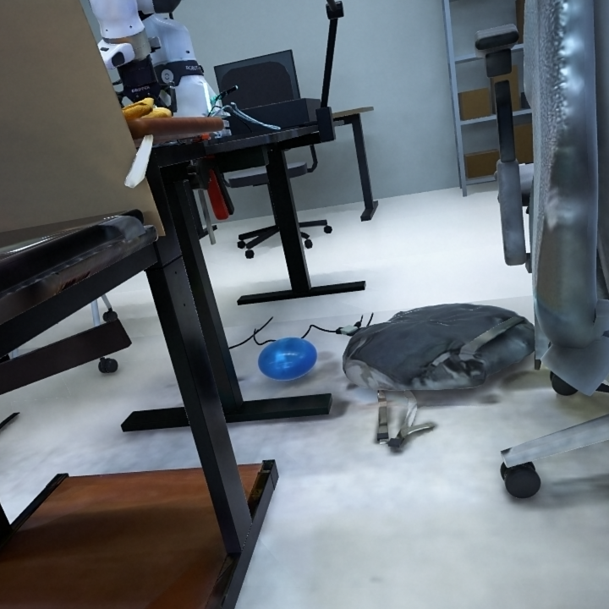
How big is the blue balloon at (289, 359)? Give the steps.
Physical span ≈ 17.4 cm
Endpoints: (258, 359), (317, 359)
Span in the image = 317 - 258 = 59 px
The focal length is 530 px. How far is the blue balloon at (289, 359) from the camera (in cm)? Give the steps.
Distance from the camera = focal length · physical span / span in the image = 530 · 17.4 / 59 = 156.3 cm
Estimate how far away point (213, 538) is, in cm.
94.6
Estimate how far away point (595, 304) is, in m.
0.515
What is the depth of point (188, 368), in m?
0.788
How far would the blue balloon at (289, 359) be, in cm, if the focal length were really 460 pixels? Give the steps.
Distance from the camera = focal length · physical span / span in the image = 460 · 17.4 / 59 = 135.7 cm
